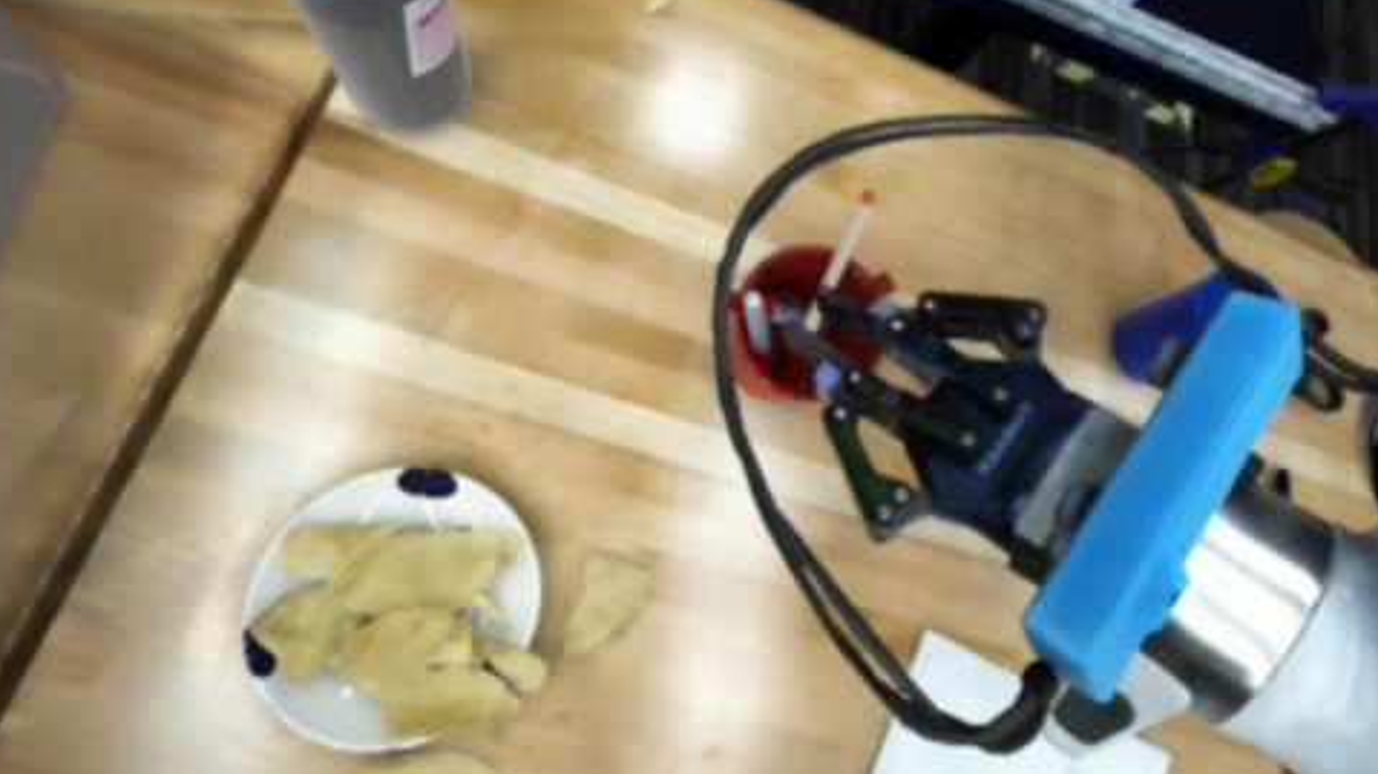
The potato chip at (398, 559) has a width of 4.0cm.
